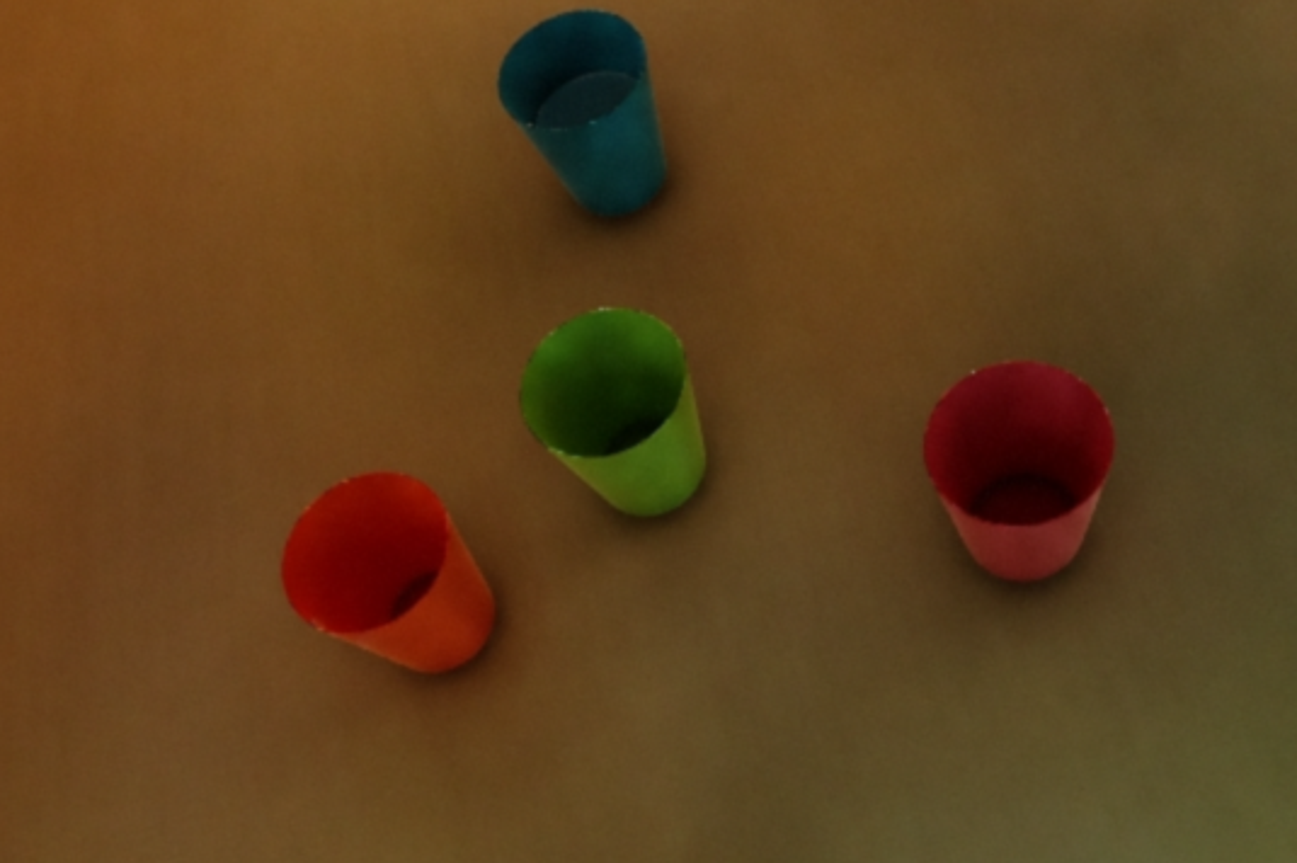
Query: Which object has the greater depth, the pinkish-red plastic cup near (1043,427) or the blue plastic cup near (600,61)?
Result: the blue plastic cup
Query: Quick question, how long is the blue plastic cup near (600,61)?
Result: roughly 99 millimetres
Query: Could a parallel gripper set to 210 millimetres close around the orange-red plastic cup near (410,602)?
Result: yes
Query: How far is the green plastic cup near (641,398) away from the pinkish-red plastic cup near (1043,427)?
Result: roughly 196 millimetres
